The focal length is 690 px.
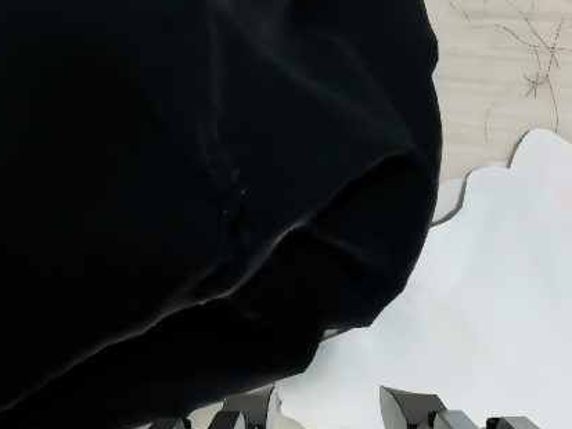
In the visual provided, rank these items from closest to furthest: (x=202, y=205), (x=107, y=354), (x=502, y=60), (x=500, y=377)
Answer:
(x=202, y=205) < (x=107, y=354) < (x=500, y=377) < (x=502, y=60)

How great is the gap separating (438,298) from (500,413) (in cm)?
5.2

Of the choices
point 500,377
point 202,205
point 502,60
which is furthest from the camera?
point 502,60

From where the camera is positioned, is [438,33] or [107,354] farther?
[438,33]

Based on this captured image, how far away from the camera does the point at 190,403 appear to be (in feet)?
0.880

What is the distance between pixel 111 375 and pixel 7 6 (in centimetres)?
13.1

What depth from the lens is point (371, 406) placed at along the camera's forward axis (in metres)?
0.278

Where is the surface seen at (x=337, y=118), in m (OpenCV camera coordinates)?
(0.018, -0.034, 0.244)

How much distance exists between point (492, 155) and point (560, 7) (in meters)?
0.102

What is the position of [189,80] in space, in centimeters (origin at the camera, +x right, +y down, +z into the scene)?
(-2.9, -4.1, 21.1)

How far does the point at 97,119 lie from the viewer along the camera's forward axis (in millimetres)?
217

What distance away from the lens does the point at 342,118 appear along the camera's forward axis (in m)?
0.244

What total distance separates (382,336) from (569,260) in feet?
0.293

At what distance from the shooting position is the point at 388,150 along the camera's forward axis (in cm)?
23.9

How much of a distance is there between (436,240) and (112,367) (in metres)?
0.147

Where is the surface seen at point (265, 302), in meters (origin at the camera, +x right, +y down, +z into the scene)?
(-0.008, 0.033, 0.257)

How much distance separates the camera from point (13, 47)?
0.219 meters

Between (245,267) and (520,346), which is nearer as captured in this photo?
(245,267)

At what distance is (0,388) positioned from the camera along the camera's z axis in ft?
0.782

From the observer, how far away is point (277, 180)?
236 mm

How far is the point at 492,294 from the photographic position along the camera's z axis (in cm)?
29.5

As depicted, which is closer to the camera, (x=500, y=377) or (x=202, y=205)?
(x=202, y=205)

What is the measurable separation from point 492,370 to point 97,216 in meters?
0.169
